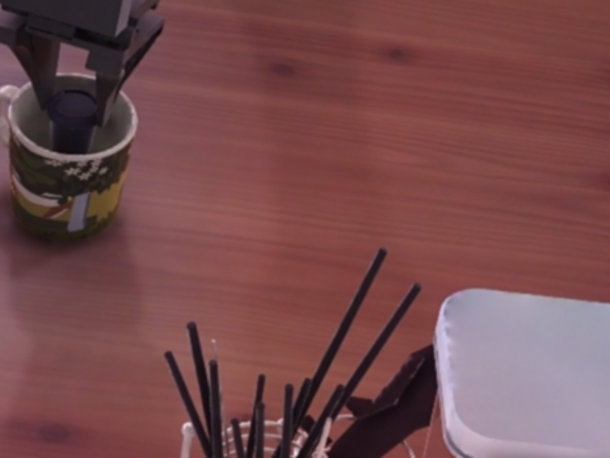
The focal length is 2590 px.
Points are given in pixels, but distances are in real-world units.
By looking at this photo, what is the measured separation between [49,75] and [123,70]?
9.8 centimetres

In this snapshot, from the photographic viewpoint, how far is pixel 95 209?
5.374ft

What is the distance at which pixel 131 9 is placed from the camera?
1524mm

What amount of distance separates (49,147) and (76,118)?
78mm

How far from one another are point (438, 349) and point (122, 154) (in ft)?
1.35

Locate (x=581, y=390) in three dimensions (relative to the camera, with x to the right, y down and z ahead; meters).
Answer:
(0.133, 0.077, 1.238)

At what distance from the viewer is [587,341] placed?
1.26 m

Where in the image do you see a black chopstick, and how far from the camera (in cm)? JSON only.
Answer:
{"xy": [238, 441], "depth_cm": 127.8}

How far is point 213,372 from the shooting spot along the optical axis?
4.194 ft

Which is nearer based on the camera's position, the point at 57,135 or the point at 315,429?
the point at 315,429

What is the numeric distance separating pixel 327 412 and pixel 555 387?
12.3 centimetres

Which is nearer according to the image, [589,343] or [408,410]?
[589,343]

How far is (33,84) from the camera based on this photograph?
1597 millimetres

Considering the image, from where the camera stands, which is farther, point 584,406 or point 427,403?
point 427,403

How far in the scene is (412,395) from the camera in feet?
4.53

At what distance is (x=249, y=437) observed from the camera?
1293 mm

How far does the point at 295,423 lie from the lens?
1.30 metres

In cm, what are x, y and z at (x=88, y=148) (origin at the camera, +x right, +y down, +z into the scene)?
(-13.7, -5.1, 163.8)
